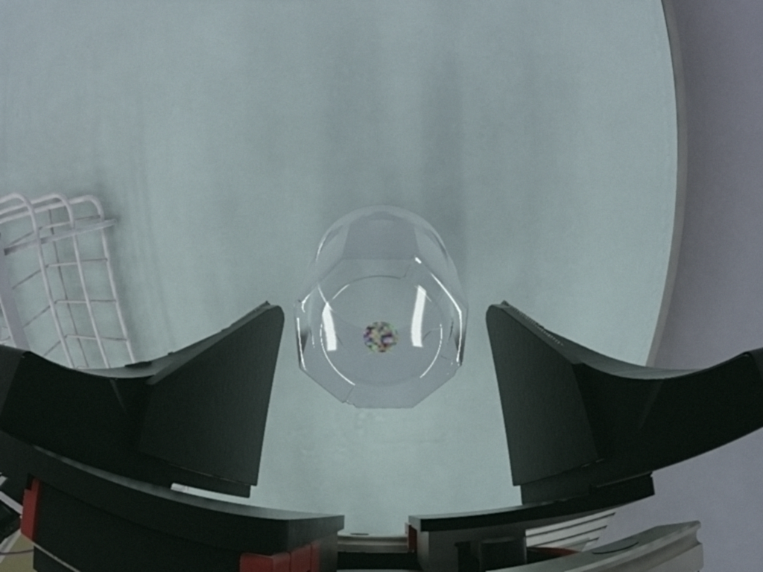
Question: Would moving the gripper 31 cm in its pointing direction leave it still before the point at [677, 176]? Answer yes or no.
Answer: no

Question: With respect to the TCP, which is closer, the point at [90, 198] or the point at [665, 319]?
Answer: point at [90, 198]

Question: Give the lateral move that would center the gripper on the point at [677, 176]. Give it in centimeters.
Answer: 25.4 right

